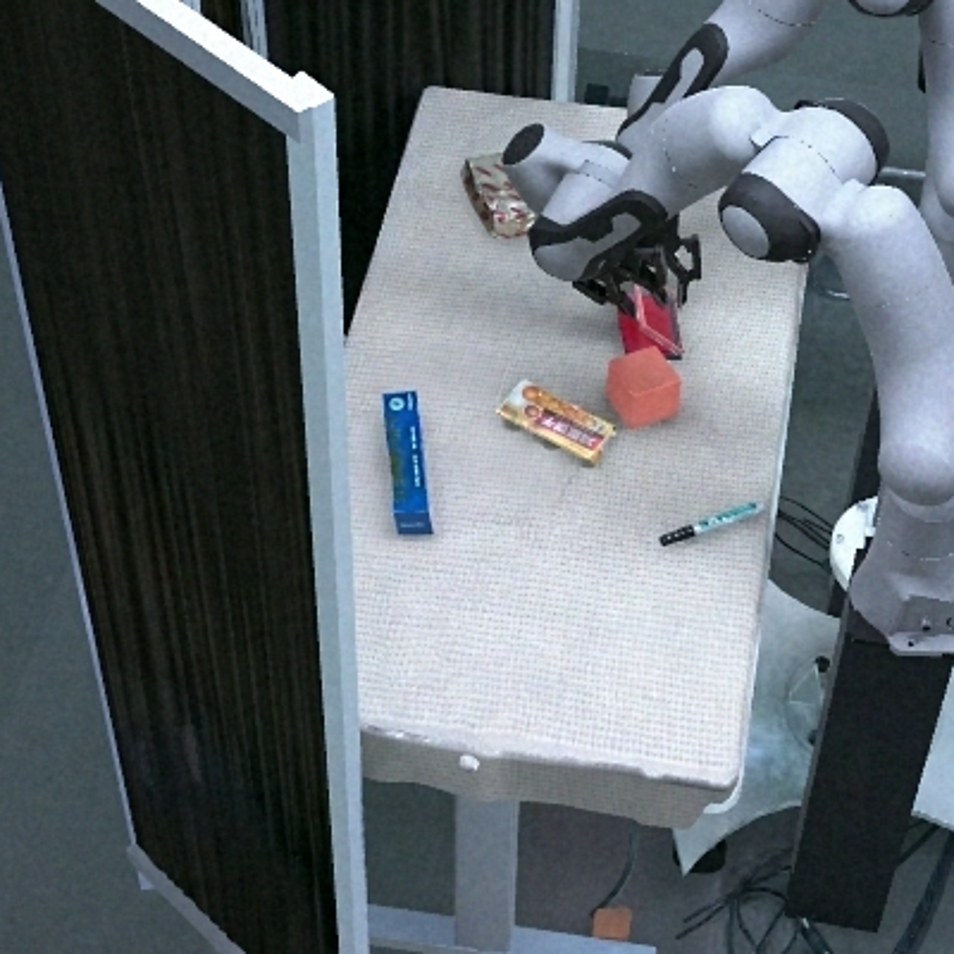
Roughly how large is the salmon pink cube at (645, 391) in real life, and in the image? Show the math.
True size ≈ 9.6 cm
Endpoints: (632, 353), (655, 421)
Apparent size = sqrt((655 - 632)^2 + (421 - 353)^2) = 72 px
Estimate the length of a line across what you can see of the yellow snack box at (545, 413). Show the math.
True size ≈ 14.8 cm
Endpoints: (509, 395), (605, 444)
Apparent size = sqrt((605 - 509)^2 + (444 - 395)^2) = 108 px
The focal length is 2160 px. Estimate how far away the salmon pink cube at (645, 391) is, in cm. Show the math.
Distance from the camera = focal length * true size / apparent size = 2160 * 9.6 / 72 = 288.0 cm
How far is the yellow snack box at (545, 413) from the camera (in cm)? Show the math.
Distance from the camera = focal length * true size / apparent size = 2160 * 14.8 / 108 = 296.0 cm
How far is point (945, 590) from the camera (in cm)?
261.9
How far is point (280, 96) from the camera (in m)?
1.65
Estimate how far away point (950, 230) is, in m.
2.86
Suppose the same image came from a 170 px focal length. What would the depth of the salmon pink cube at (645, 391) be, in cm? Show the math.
Distance from the camera = focal length * true size / apparent size = 170 * 9.6 / 72 = 22.7 cm
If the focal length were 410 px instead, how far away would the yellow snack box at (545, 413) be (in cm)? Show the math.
Distance from the camera = focal length * true size / apparent size = 410 * 14.8 / 108 = 56.2 cm
